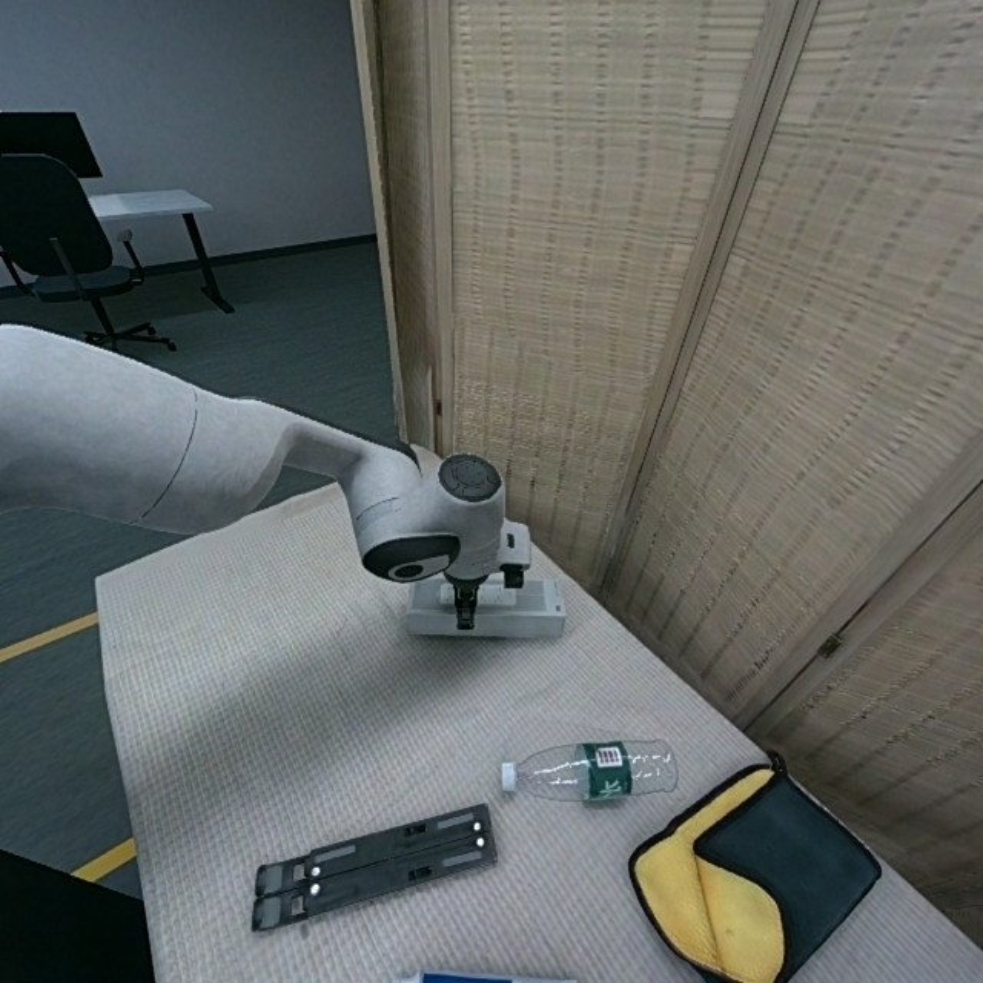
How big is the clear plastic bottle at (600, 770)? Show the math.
Physical span ≈ 21.0 cm
Opposite edges: (513, 776), (677, 765)
Apparent span = √((677 - 513)² + (776 - 765)²) = 164 px
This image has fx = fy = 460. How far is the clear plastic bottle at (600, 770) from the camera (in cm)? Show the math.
Depth = focal length · physical span / apparent span = 460 · 21.0 / 164 = 58.9 cm
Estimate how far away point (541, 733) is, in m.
0.673
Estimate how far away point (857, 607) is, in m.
0.619
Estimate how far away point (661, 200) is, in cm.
73.8
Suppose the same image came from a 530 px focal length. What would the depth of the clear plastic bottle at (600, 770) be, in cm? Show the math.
Depth = focal length · physical span / apparent span = 530 · 21.0 / 164 = 67.9 cm
